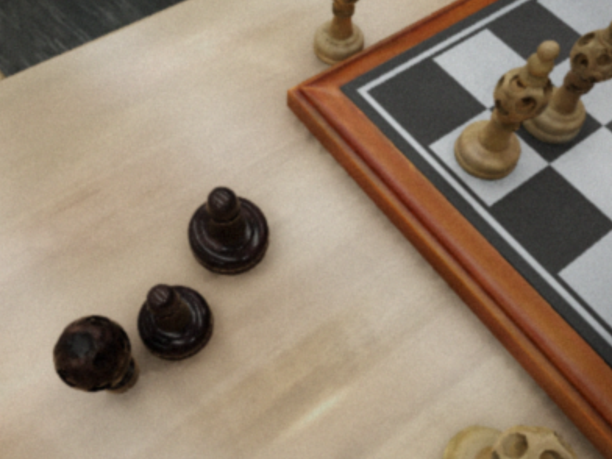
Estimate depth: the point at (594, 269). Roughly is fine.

22 cm.

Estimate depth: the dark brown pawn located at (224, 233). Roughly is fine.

22 cm.

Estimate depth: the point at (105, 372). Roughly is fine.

18 cm.

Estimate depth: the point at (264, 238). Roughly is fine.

23 cm.

